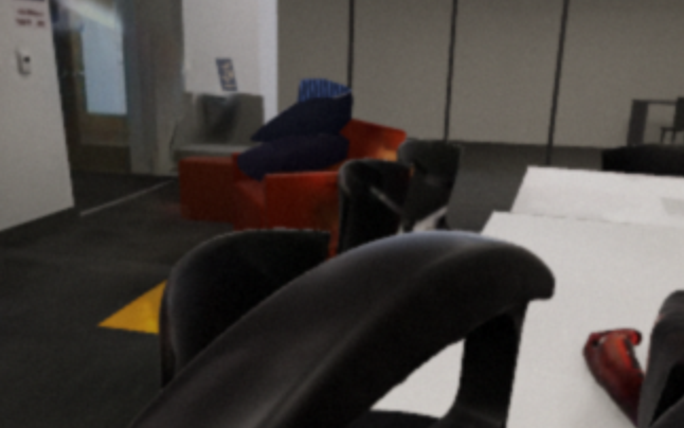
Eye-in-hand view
<question>What's the straight distance from the surface at (x=365, y=276) over to the surface at (x=308, y=340) (inches)?</question>
<answer>Approx. 0.6in</answer>
<question>Is distance camera to the surface at (x=373, y=380) smaller than 1in?</question>
<answer>Nope</answer>
<question>How far does the surface at (x=365, y=276) lie from the point of view of this shot (inches)?</question>
<answer>Approx. 2.9in</answer>
<question>Is the surface at (x=308, y=340) less than 4in out from the lens?</question>
<answer>Yep</answer>
<question>What is the depth value of the surface at (x=310, y=357) (inches)?</question>
<answer>Approx. 2.4in</answer>
